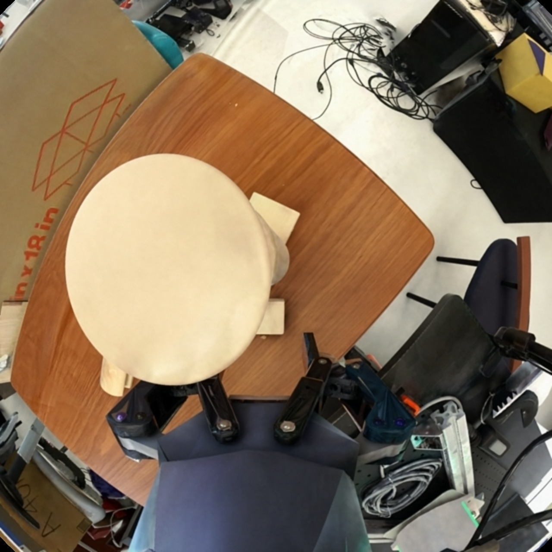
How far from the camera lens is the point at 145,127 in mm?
219

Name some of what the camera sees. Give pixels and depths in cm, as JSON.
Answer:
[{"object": "coiled grey cable", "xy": [395, 505], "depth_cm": 30.0}]

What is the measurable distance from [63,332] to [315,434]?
32.2 cm

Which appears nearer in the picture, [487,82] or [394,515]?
[394,515]

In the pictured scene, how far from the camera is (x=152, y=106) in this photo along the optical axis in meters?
0.216

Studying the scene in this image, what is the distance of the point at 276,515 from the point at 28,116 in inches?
12.63

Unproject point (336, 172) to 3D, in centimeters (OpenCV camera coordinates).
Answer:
(5.5, -9.5, 22.5)

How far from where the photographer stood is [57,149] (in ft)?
0.611

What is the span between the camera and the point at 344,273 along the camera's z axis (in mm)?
236

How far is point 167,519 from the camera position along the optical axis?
1.56 inches

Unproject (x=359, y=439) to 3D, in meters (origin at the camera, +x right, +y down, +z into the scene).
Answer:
(0.037, 0.071, 0.095)

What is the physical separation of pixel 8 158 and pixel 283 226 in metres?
0.279

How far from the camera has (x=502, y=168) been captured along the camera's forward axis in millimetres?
717

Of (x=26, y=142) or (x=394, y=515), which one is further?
(x=394, y=515)

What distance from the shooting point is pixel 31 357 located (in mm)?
255

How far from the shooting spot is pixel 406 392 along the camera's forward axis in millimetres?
287

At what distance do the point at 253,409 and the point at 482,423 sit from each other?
47.2 centimetres

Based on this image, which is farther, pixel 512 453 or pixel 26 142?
pixel 512 453
